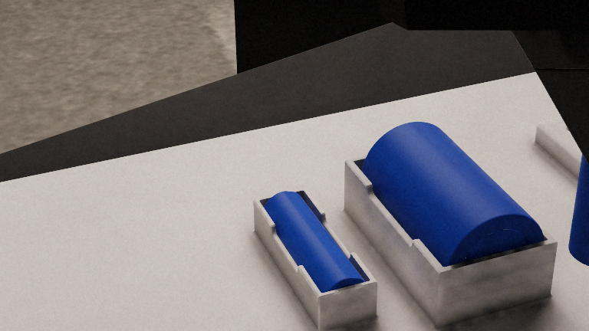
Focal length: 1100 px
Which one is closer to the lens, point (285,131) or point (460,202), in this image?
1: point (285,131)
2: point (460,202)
2
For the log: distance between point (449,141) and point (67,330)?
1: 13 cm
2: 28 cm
1
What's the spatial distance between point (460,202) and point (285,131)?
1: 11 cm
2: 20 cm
1
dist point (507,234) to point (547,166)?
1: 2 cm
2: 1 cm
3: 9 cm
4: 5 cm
3
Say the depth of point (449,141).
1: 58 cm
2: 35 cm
2
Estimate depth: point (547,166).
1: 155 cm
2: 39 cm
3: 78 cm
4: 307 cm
2
